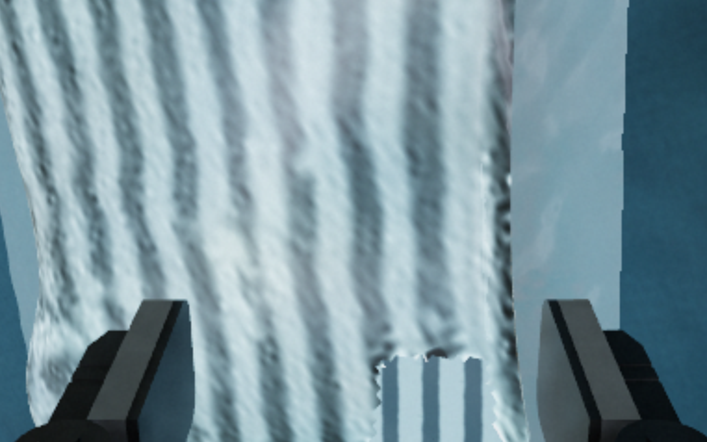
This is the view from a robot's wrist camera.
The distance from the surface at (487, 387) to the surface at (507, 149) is 2.6 inches.
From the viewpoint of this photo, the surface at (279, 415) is 12.2 inches away.
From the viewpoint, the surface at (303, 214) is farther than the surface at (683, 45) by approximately 1.9 inches.
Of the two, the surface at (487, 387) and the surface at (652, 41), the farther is the surface at (487, 387).
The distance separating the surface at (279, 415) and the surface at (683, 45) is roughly 6.1 inches.
